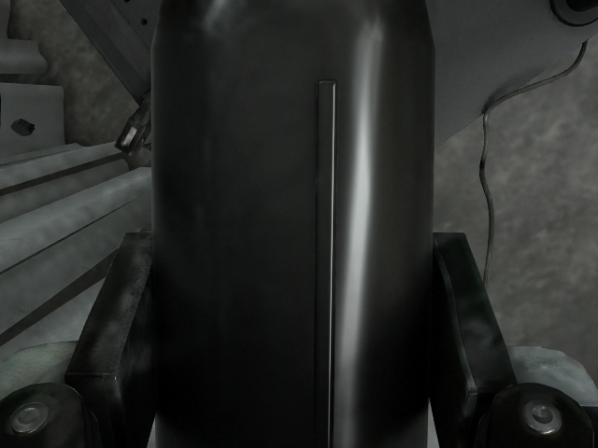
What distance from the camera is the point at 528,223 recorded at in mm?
1435

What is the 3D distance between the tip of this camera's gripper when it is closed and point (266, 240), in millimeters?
31

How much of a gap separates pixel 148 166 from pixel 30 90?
0.931ft

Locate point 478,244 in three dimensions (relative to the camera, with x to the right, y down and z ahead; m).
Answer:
(0.381, 0.043, 1.452)

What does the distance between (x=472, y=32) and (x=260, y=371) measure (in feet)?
1.920

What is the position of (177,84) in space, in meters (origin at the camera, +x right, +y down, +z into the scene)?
(-0.017, -0.020, 0.099)

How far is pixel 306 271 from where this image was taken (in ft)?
0.319

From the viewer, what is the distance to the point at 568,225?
142.8cm

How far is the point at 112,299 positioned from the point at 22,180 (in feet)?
3.370

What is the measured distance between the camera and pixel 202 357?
10.2 cm

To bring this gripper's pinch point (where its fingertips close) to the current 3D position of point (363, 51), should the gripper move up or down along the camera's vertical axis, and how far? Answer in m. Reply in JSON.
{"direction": "up", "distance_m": 0.032}

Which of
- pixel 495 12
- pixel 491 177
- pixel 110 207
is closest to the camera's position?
pixel 495 12

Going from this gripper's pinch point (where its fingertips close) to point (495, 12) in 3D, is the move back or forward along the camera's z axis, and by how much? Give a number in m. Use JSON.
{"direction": "forward", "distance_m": 0.494}

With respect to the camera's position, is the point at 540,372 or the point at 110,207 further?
the point at 110,207

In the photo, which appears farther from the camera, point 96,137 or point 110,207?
point 96,137

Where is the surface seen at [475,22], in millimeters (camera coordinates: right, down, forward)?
(161, -184, 624)

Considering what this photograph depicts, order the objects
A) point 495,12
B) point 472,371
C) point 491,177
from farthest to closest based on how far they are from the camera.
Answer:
point 491,177, point 495,12, point 472,371

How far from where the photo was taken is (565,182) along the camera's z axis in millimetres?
1414

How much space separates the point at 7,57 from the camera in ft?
4.304

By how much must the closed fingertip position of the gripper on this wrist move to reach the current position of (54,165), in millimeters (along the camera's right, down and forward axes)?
(-406, -106, 1026)

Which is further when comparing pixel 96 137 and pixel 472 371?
pixel 96 137

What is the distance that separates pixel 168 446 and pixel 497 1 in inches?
23.50

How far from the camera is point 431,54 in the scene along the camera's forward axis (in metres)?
0.102

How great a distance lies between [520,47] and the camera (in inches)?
24.56

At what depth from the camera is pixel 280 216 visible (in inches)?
3.80

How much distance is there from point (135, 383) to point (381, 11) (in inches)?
2.50

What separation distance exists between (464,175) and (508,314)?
314 millimetres
